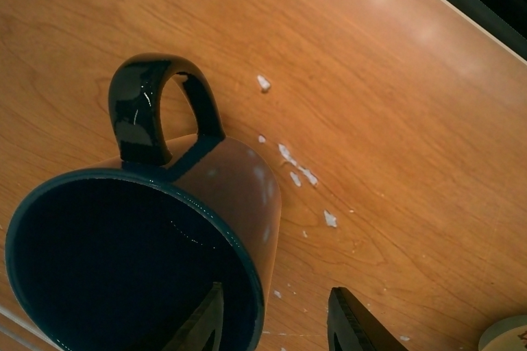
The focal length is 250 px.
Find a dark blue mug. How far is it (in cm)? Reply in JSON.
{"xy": [66, 271], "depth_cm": 10.5}
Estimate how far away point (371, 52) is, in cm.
13.0
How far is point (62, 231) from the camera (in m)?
0.101
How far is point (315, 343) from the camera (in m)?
0.196
